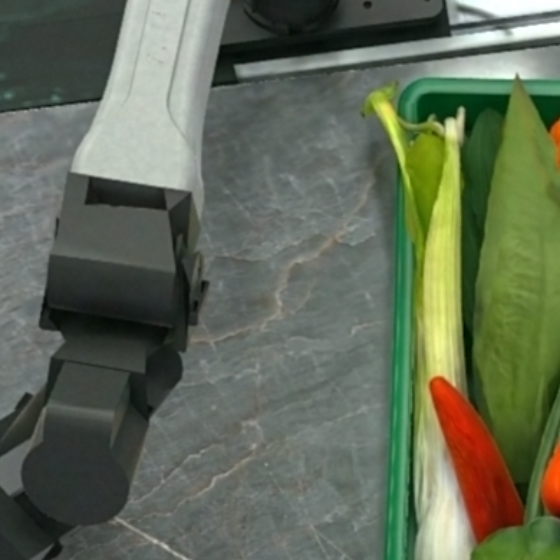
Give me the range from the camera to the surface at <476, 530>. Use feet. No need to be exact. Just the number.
7
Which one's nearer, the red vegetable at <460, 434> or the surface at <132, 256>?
surface at <132, 256>
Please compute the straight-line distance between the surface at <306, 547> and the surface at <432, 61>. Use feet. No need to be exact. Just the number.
1
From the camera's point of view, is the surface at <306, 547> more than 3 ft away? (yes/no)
yes
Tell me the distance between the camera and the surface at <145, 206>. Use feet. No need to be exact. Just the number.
6
